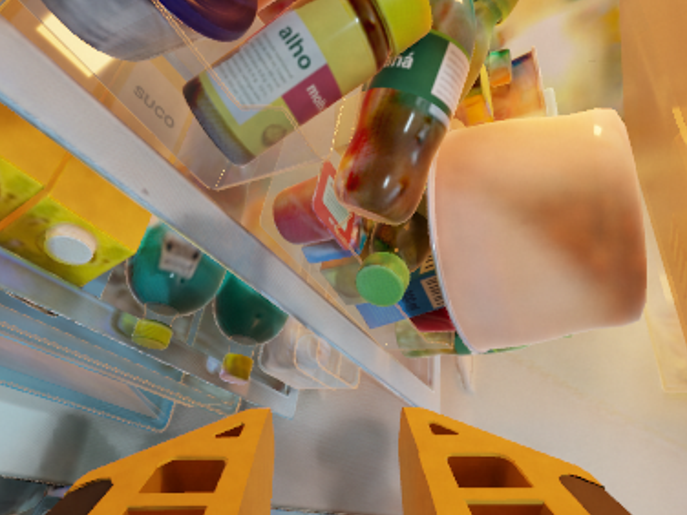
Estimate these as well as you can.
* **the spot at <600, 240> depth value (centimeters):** 22.9
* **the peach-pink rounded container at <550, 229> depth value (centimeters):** 23.7
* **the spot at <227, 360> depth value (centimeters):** 44.3
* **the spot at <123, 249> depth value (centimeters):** 34.6
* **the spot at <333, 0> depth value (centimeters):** 20.4
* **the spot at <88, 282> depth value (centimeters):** 36.7
